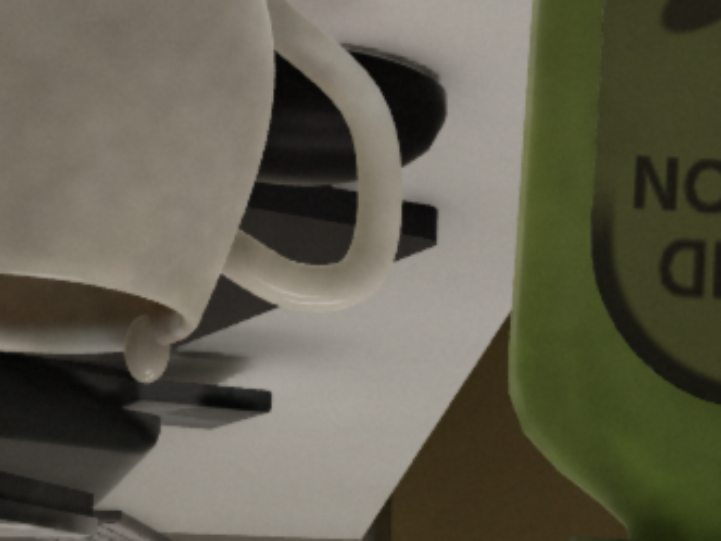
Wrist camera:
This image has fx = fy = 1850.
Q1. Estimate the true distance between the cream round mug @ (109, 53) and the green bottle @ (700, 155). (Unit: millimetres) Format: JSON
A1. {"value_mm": 229}

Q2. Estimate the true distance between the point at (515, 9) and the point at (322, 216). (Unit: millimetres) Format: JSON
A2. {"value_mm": 178}

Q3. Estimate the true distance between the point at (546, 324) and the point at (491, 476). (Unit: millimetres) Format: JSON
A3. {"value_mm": 1738}

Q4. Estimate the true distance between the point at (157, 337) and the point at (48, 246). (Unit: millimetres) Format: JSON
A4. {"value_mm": 68}

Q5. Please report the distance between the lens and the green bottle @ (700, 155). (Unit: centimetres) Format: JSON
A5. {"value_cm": 16.5}

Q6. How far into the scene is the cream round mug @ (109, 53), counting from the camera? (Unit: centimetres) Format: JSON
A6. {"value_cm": 37.7}

